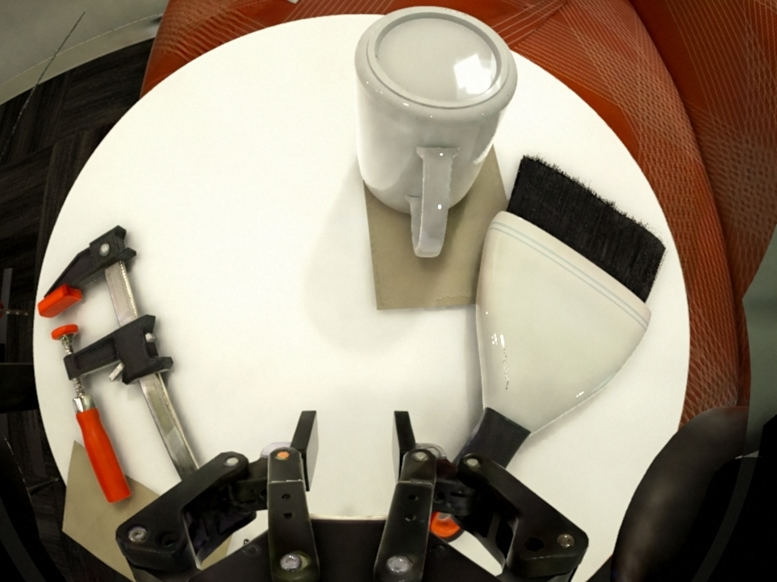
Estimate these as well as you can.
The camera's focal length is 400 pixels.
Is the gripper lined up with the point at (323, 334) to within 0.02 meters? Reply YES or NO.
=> NO
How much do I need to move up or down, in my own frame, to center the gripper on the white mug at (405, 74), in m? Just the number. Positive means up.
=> 0.168
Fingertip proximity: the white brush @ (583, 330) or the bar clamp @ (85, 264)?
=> white brush
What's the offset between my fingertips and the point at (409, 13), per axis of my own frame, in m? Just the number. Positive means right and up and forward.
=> [0.028, 0.210, 0.027]
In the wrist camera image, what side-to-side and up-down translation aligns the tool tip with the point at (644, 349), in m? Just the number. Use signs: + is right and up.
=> [0.234, 0.006]
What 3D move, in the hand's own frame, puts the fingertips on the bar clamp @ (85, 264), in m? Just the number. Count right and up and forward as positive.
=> [-0.228, 0.073, 0.106]
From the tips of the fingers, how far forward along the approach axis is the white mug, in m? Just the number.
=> 0.017
